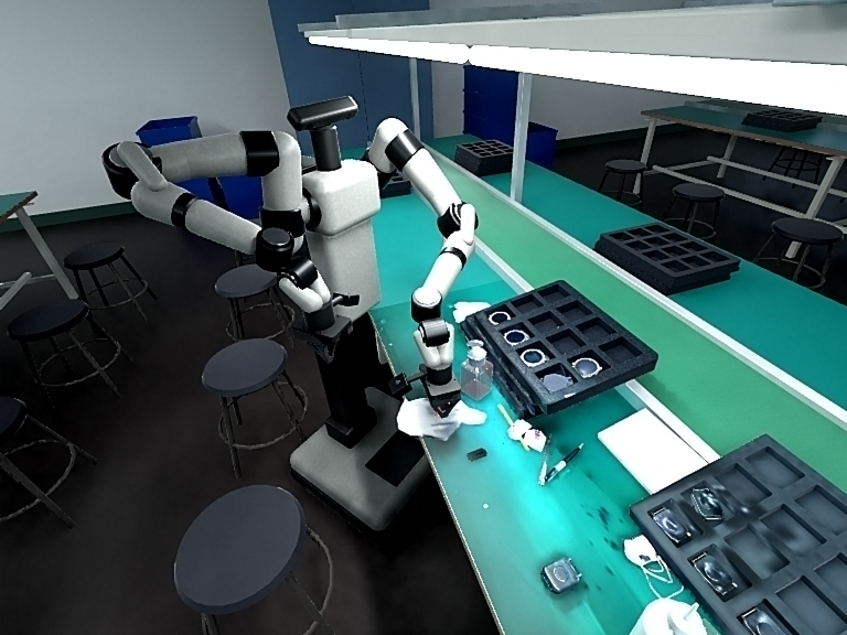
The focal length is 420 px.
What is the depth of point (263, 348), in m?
1.675
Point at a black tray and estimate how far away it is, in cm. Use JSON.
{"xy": [781, 522], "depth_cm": 67.7}
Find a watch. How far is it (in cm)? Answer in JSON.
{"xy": [561, 570], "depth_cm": 66.9}
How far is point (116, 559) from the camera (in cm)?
147.3
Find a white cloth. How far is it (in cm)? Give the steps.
Location: (411, 419)
Opposite edges: (398, 415), (474, 423)
Apparent size = √((474 − 398)² + (423 − 415)²) = 76 px
True size ≈ 17.5 cm
Depth = focal length × true size ÷ apparent size = 420 × 17.5 ÷ 76 = 96.7 cm
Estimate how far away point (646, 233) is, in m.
1.535
